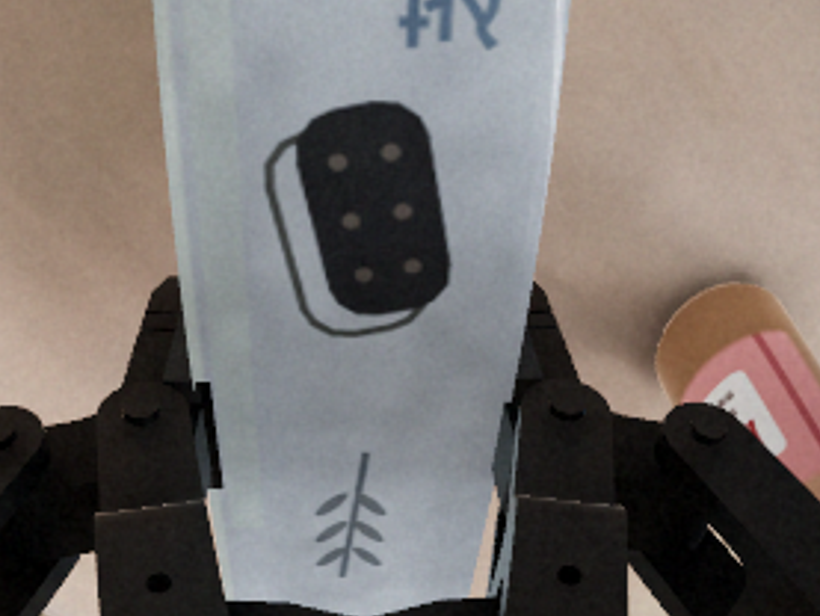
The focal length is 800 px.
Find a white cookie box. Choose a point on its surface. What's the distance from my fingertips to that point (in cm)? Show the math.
Where the fingertips would meet: pixel (348, 309), depth ~ 13.7 cm
White cookie box: pixel (389, 321), depth ~ 9.9 cm
Forward = object depth - fingertip depth = 9.9 - 13.7 = -3.8 cm
Right of the fingertips ~ 0.4 cm
Down from the fingertips ~ -0.4 cm
Total distance = sqrt(forward**2 + right**2 + down**2) = sqrt((-3.8)**2 + 0.4**2 + (-0.4)**2) = 3.8 cm
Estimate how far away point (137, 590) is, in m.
0.07
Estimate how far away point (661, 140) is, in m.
0.23
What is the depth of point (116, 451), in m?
0.09
